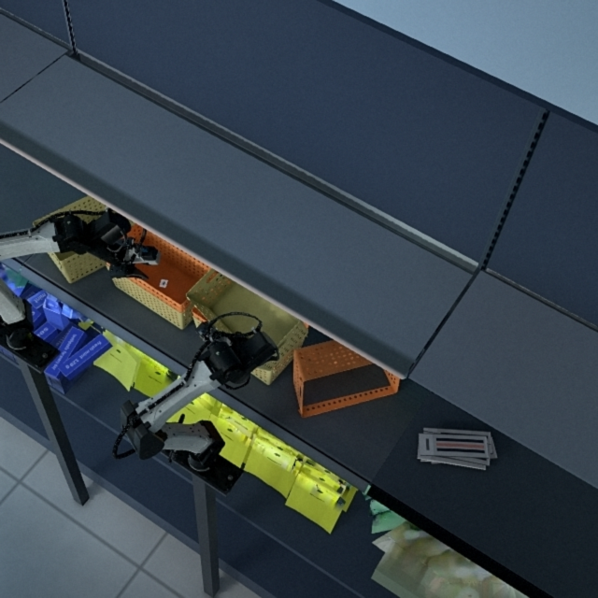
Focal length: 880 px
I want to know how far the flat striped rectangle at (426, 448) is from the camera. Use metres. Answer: 2.3 m
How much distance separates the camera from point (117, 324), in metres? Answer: 2.5 m
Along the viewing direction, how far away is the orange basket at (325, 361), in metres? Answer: 2.3 m
